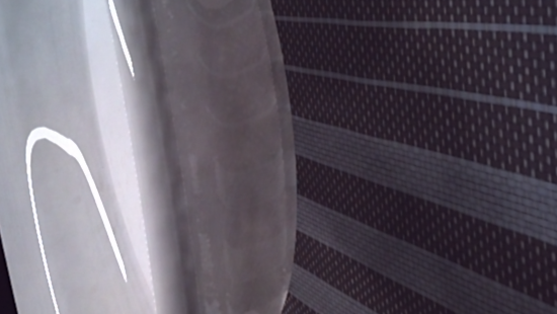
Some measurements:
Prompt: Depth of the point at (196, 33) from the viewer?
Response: Looks like 0.109 m.

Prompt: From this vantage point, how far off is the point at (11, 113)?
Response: Depth: 0.252 m.

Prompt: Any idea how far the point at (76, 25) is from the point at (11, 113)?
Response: Best guess: 0.035 m.

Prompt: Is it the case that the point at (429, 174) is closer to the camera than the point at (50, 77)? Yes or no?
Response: Yes.

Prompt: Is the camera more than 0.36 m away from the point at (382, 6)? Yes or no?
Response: No.

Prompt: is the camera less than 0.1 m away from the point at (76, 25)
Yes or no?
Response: No.

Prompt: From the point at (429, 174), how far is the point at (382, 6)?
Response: That's roughly 0.036 m.

